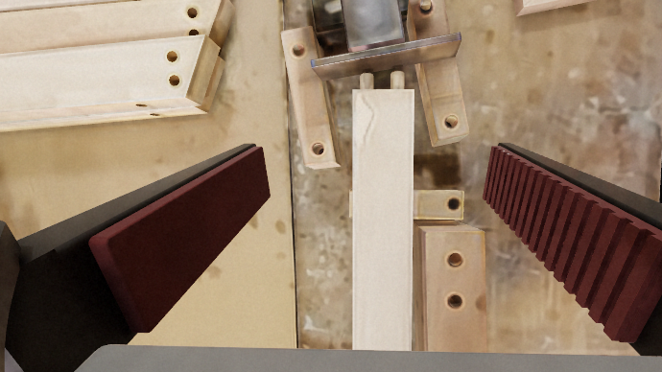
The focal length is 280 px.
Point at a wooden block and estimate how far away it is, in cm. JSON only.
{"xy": [438, 102], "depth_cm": 21.5}
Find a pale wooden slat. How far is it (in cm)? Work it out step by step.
Pixel: (386, 216)
Edge pixels: (353, 210), (413, 210)
Apparent span = 413 - 353 = 60 px
Real span ≈ 4.3 cm
Depth = focal length × real span / apparent span = 280 × 4.3 / 60 = 20.1 cm
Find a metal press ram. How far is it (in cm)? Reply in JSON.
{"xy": [363, 25], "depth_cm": 18.1}
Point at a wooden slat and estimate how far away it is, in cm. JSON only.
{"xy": [101, 83], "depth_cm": 21.1}
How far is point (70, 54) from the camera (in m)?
0.210
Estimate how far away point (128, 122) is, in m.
0.252
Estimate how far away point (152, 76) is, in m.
0.209
